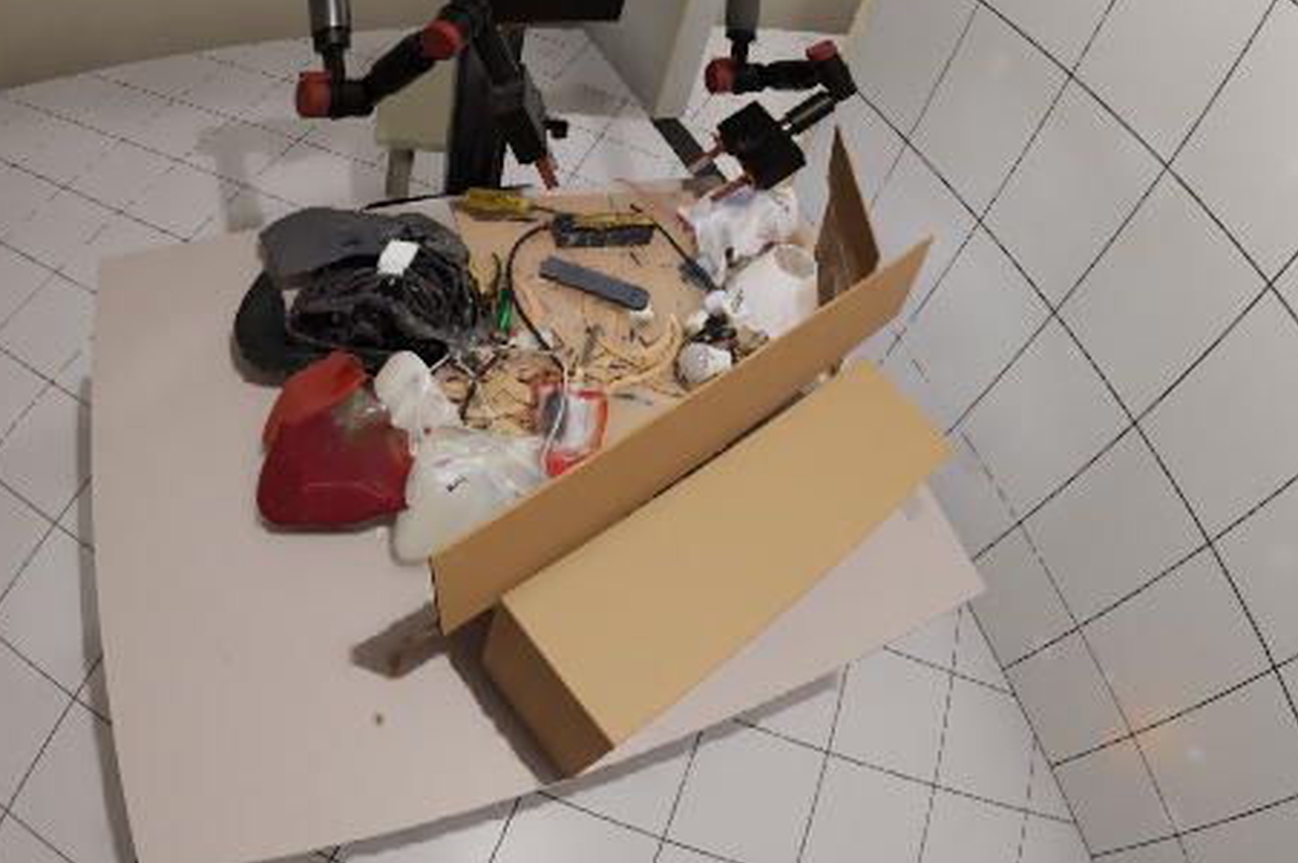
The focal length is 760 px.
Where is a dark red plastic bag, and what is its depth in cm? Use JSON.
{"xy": [329, 490], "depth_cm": 82.2}
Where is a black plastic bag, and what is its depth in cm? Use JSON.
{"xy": [318, 228], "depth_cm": 111.2}
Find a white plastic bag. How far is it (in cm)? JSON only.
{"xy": [507, 470], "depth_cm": 90.0}
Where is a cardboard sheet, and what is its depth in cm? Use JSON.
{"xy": [565, 317], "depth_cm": 114.3}
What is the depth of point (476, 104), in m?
1.65
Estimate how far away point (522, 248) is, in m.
1.22
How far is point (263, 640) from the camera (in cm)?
77.8
